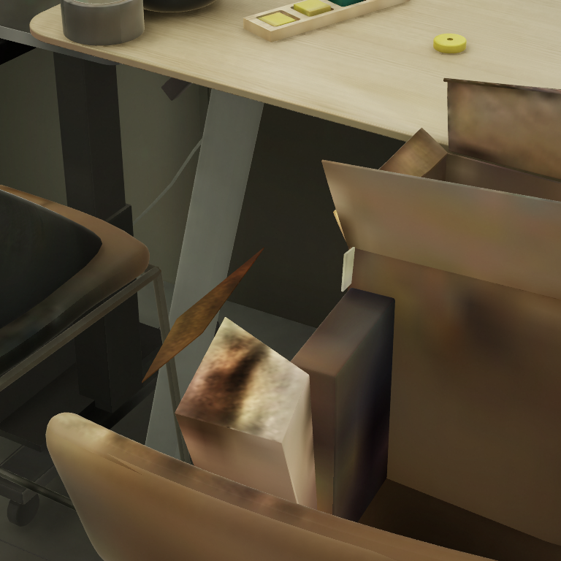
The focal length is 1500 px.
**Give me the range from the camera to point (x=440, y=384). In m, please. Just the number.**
1.36

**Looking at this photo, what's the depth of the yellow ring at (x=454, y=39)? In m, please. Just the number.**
1.70

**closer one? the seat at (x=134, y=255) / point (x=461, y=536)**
point (x=461, y=536)

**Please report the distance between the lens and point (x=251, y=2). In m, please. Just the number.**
1.83

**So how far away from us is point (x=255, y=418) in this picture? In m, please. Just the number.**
1.14

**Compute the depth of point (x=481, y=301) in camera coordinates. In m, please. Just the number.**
1.29

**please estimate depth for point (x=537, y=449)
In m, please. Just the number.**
1.33

